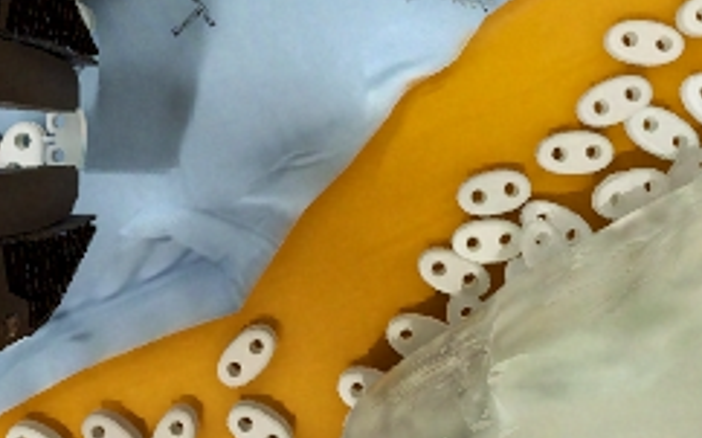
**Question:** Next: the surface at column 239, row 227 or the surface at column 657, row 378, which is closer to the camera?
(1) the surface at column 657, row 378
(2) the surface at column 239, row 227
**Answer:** 1

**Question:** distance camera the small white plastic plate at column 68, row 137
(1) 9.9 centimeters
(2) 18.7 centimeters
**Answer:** 2

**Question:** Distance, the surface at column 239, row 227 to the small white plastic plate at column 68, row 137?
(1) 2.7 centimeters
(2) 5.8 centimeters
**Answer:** 2

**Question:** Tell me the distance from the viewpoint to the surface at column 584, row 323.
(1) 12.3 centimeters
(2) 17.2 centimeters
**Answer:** 2

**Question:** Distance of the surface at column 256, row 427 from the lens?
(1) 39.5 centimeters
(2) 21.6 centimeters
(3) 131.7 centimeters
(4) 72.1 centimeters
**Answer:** 2

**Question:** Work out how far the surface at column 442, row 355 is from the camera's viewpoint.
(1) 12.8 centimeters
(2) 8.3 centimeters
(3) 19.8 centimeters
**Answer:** 3

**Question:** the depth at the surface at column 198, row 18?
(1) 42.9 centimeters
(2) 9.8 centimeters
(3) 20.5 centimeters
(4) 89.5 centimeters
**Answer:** 3

